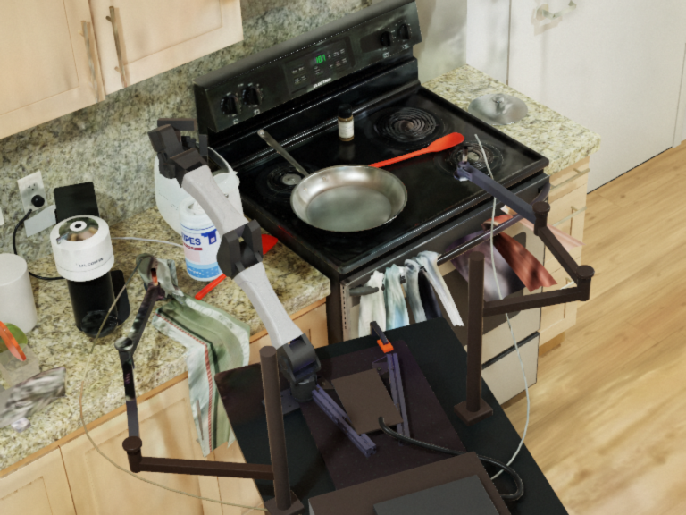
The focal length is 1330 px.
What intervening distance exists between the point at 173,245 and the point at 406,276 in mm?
651

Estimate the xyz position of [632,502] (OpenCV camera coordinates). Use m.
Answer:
(0.861, 0.726, 3.956)

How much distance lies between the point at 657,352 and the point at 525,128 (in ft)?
3.195

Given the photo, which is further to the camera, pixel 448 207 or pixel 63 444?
pixel 448 207

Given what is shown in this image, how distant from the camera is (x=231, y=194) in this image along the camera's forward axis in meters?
3.556

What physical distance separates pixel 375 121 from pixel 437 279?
2.119 feet

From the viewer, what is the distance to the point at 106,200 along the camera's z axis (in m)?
3.673

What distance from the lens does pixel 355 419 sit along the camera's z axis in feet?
9.857

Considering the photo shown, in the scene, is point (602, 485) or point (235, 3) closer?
point (235, 3)

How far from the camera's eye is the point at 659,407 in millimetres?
4264

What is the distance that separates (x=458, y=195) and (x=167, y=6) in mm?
1000

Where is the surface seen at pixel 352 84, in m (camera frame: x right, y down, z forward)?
(0.028, -0.517, 3.983)

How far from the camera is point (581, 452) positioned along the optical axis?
412.2 centimetres

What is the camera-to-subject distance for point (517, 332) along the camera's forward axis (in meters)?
4.090

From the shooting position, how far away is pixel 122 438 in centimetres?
331.7

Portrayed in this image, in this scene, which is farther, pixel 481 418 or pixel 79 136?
pixel 79 136

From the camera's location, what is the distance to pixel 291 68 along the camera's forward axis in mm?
3774
